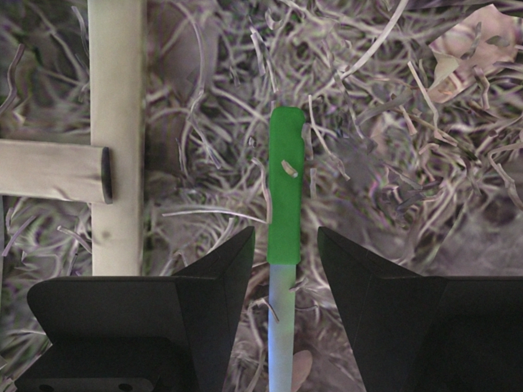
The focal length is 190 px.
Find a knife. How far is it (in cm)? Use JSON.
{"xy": [281, 355], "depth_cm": 13.6}
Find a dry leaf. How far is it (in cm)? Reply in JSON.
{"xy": [450, 79], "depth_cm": 12.3}
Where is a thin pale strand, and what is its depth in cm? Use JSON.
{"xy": [187, 211], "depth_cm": 12.8}
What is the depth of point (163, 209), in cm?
14.5
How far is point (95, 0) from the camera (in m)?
0.10
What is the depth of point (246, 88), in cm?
14.8
